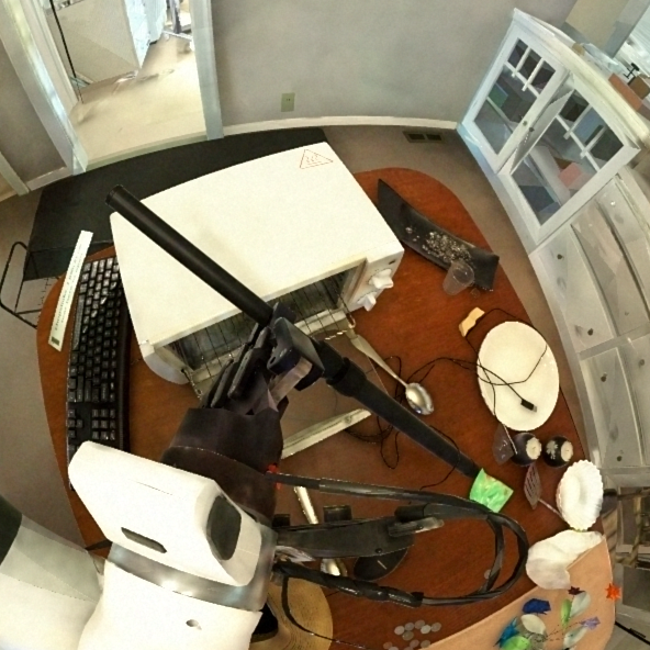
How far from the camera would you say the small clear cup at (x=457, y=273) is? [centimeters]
62.9

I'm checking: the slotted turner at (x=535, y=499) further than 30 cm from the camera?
yes

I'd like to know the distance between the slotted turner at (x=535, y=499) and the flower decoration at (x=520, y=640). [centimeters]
32.0

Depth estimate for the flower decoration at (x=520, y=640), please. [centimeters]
36.5

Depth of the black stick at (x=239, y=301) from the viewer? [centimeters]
26.6

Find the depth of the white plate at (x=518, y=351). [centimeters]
61.7

